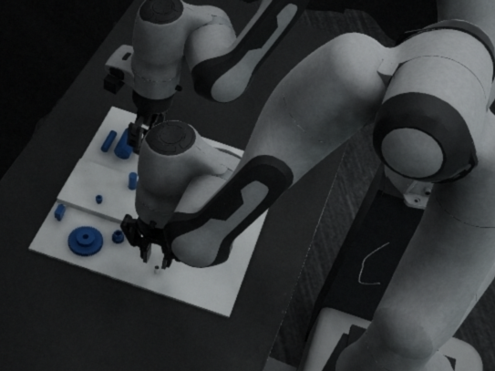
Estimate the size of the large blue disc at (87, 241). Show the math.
Real size ≈ 6.3 cm
Edges: (67, 241), (103, 241)
Size in the image = 103 − 67 = 36 px
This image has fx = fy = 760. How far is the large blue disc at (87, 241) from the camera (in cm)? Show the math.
Depth = focal length × real size / size in the image = 760 × 6.3 / 36 = 133.0 cm
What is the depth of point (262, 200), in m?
0.965
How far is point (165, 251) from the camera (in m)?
1.286
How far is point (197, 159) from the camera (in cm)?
107.3
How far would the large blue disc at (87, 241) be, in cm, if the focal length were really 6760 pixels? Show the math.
Depth = focal length × real size / size in the image = 6760 × 6.3 / 36 = 1183.0 cm
